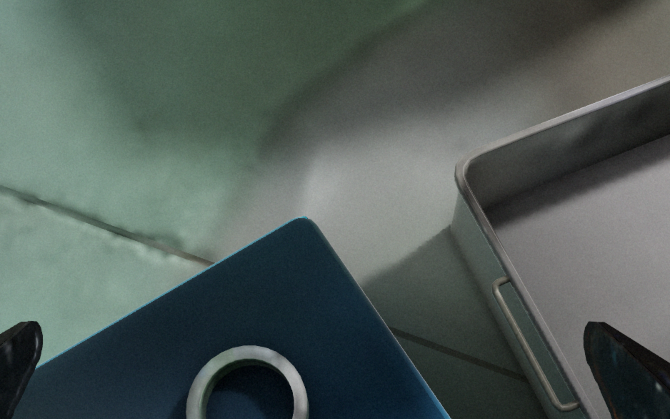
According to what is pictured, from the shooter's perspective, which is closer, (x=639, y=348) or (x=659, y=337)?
(x=639, y=348)

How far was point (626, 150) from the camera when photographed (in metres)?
0.636

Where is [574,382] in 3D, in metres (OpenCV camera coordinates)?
(0.163, 0.118, 0.438)

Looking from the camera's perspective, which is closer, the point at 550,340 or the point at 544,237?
the point at 550,340

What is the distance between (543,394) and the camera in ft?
1.709

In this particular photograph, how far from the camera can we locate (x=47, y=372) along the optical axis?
300mm

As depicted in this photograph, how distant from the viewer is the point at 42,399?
29.4 centimetres

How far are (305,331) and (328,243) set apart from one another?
5.0cm

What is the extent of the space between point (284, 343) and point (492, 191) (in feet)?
1.114

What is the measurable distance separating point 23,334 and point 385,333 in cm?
21.6

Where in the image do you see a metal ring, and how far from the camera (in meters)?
(251, 352), 0.286 meters

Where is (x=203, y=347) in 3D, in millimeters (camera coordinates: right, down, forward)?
(-63, 66, 304)

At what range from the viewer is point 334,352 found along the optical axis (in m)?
0.302

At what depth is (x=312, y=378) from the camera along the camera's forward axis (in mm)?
297

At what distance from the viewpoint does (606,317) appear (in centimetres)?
56.7

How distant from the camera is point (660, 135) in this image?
2.096ft

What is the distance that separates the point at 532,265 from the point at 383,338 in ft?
1.058
